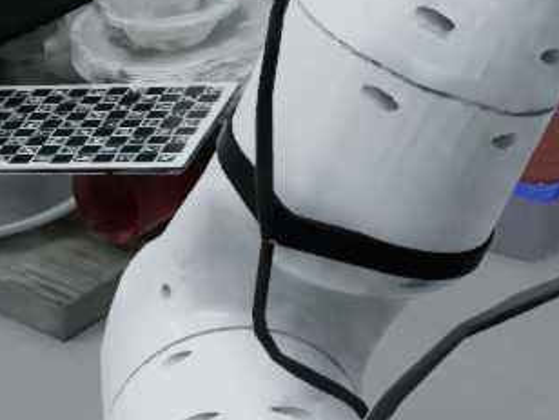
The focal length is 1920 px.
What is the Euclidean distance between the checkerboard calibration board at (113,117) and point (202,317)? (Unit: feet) 3.4
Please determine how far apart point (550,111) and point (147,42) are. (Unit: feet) 4.4
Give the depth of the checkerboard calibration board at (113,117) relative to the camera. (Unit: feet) 6.0
